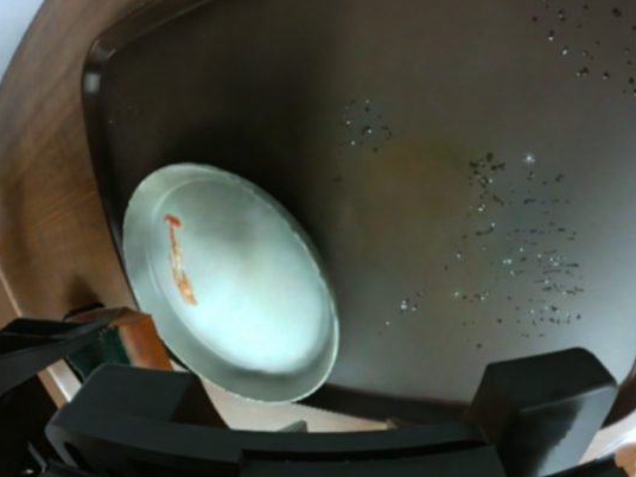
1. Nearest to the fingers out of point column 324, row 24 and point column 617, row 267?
Point column 617, row 267 is nearest.
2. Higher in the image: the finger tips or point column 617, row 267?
In the image, point column 617, row 267 appears higher than the finger tips.
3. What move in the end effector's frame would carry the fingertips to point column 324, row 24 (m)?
The TCP reaches point column 324, row 24 after a tool-frame translation of 0.011 m to the left, 0.173 m up and 0.080 m forward.
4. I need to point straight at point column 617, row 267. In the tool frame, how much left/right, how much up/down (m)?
The sideways and vertical offset from the gripper's axis to point column 617, row 267 is 0.140 m to the right and 0.062 m up.
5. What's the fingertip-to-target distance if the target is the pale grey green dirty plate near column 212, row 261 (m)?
roughly 0.150 m
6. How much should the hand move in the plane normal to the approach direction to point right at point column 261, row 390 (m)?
Move 0.063 m to the left and 0.076 m down.
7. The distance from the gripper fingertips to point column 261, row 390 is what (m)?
That's about 0.139 m.
